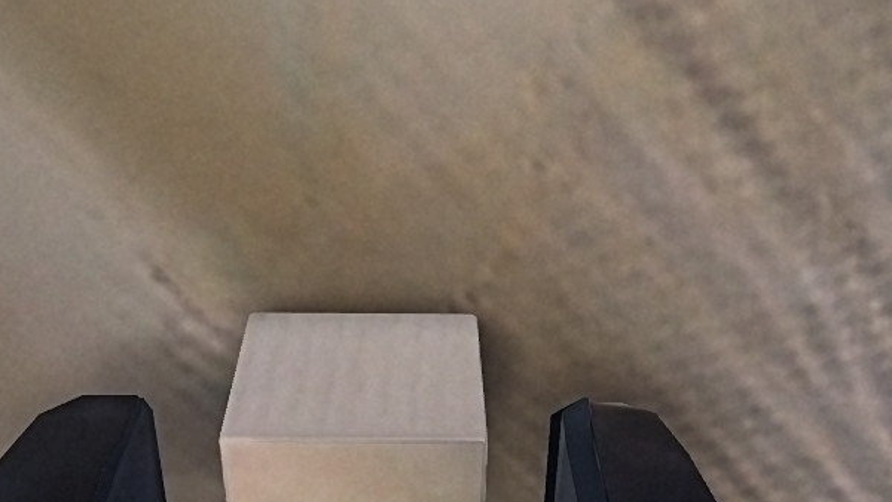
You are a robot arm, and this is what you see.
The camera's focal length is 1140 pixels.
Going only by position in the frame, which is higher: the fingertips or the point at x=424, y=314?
In the frame, the point at x=424, y=314 appears higher than the fingertips.
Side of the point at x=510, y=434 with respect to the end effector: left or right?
Looks like right.
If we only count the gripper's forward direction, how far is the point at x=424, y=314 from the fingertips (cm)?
It's 1.3 cm.
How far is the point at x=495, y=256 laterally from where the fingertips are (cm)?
Maybe 1.8 cm right.
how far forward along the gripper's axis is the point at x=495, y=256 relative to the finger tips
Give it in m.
0.014 m or so.
